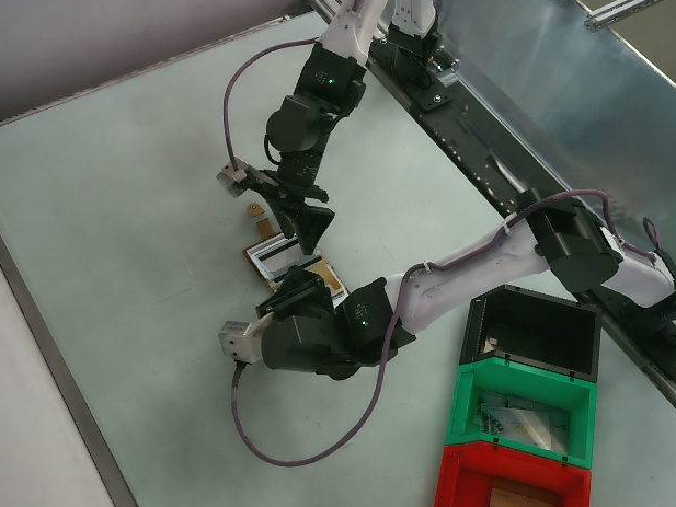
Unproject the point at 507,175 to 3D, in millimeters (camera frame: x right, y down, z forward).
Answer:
(294, -135, 1296)

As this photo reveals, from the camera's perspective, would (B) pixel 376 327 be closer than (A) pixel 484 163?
Yes

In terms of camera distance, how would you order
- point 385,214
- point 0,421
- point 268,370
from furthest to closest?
1. point 385,214
2. point 268,370
3. point 0,421

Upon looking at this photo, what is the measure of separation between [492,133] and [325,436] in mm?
642

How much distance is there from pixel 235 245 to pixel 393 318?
0.426 meters

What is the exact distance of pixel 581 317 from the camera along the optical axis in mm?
1085

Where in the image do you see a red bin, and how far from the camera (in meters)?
(470, 493), 0.994 meters

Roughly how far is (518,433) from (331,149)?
1.880 feet

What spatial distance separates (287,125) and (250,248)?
0.856ft

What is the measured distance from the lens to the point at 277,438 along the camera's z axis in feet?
3.343

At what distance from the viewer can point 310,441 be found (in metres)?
1.020

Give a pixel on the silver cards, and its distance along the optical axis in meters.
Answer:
(488,399), 1.064 meters

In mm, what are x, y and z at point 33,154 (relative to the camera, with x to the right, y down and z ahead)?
(-511, -165, 1255)

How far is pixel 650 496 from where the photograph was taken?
3.318 feet

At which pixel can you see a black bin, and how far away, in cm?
(569, 329), 111.8 cm

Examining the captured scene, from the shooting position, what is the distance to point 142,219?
1.199 metres

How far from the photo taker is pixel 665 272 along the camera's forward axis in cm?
100.3

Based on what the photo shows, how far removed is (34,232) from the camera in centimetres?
117.2

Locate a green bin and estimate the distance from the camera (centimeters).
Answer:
(583, 400), 102.0 centimeters

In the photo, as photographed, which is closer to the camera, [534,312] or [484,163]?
[534,312]

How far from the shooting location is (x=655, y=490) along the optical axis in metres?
1.017
